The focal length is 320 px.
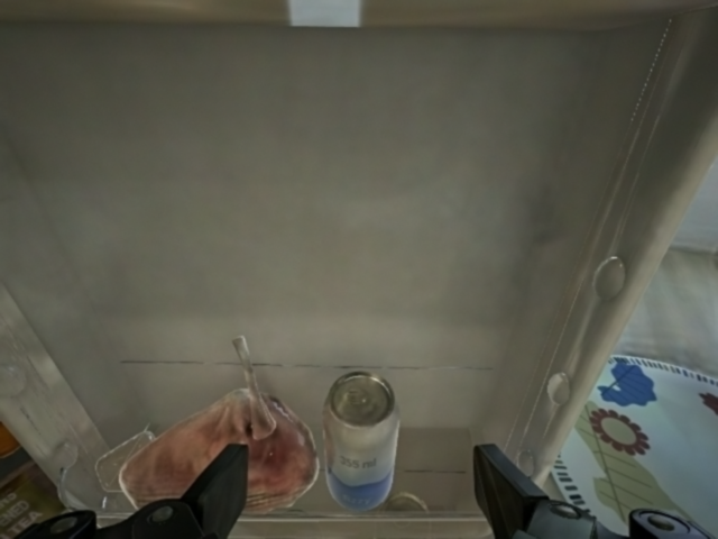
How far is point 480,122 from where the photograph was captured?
217mm

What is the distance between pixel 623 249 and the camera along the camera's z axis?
0.571ft

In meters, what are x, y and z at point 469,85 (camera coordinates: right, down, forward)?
(0.070, -0.117, 0.206)

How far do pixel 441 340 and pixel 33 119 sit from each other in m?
0.35

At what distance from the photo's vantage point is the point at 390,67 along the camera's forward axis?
0.20 m

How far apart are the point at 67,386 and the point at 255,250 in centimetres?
19.9

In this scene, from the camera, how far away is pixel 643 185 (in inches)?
6.37

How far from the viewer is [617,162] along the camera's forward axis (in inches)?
7.03

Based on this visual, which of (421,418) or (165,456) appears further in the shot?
(421,418)

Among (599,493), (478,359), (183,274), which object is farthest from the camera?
(599,493)

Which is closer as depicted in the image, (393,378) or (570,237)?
(570,237)

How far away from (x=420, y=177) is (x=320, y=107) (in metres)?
0.08

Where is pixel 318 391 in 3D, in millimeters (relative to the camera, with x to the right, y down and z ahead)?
(-44, 131, 348)

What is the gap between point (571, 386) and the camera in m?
0.22

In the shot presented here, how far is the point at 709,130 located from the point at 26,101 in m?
0.38

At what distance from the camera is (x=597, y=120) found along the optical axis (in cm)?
19.5

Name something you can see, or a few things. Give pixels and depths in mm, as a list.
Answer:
- white blue container [350,465]: 259 mm

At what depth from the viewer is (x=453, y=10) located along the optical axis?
147mm
